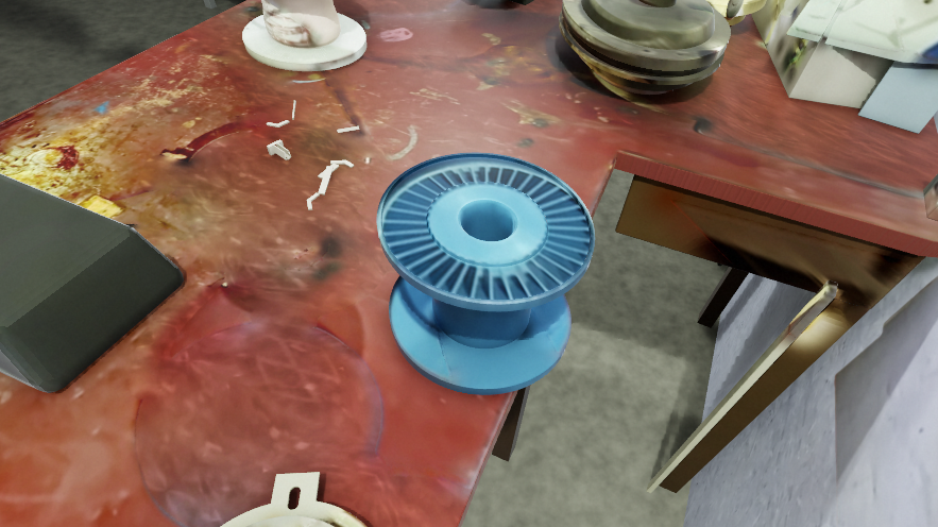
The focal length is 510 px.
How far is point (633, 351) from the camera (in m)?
1.31
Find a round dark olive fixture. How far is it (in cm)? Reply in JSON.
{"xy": [651, 57], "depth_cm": 53.4}
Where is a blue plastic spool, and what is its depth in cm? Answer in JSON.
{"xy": [507, 288], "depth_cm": 27.6}
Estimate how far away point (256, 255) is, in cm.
39.4
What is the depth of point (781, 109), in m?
0.63
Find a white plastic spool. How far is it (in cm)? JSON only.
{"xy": [306, 10], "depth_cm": 53.5}
